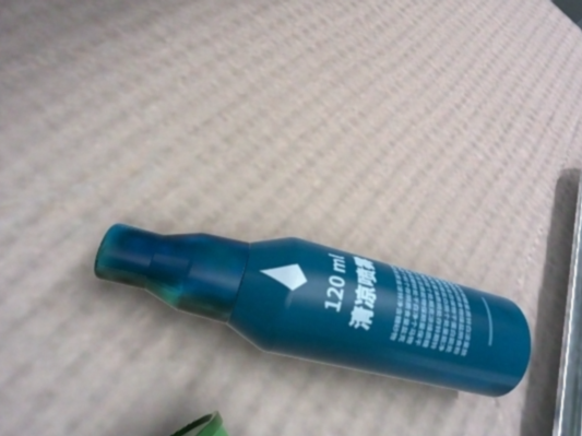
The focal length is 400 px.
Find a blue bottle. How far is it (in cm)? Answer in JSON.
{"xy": [414, 326], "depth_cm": 13.8}
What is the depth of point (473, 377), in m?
0.15
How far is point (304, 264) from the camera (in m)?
0.13
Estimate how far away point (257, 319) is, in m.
0.13
